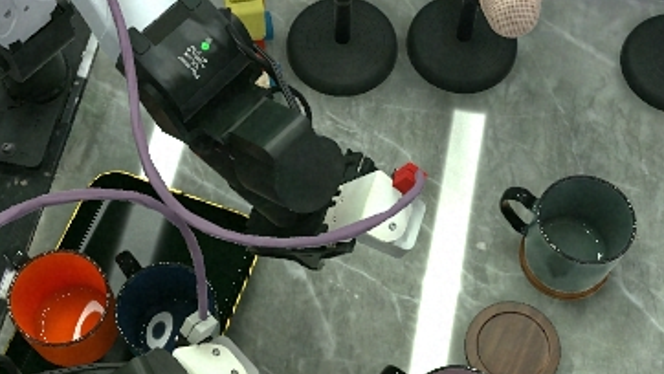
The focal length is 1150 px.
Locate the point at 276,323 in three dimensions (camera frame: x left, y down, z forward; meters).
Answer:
(0.053, 0.131, 1.097)

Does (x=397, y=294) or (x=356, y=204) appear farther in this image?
(x=397, y=294)

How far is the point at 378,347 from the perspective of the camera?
1.09 metres

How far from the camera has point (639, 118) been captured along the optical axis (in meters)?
1.19

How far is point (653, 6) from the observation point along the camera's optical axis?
1.25 metres

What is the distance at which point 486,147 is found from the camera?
1.18 meters

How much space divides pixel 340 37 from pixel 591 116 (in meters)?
0.28

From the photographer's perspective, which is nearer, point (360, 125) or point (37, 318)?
point (37, 318)

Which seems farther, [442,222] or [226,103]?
[442,222]

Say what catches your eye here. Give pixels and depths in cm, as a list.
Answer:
- grey-green cup (564, 224): 112.5 cm
- dark brown coaster (527, 358): 108.0 cm
- orange cup (63, 296): 109.1 cm

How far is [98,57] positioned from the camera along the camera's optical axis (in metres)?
1.21

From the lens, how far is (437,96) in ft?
3.94

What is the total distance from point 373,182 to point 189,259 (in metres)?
0.33

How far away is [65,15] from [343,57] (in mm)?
293

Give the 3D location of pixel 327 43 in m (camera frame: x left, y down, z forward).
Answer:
(0.005, -0.150, 1.200)

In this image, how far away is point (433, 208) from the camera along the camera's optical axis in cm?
114.8

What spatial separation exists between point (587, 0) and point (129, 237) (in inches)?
21.87

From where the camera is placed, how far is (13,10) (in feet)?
3.27
